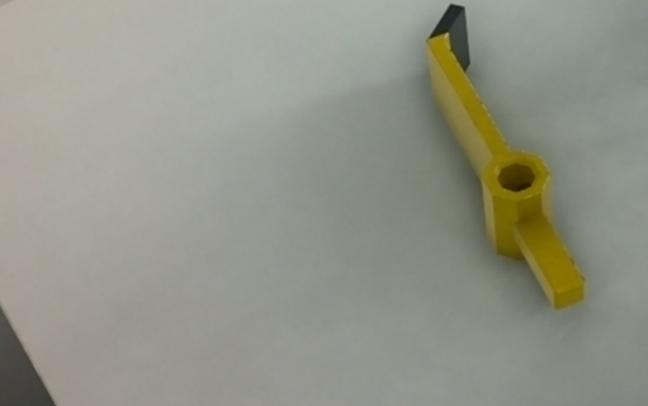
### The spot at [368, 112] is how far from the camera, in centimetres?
44.0 centimeters

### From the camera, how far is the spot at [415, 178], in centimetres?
42.1 centimeters

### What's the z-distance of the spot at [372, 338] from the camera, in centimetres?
38.7 centimeters

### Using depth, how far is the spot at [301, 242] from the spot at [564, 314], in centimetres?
7.8 centimeters

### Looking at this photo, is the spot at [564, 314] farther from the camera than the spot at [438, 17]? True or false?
False

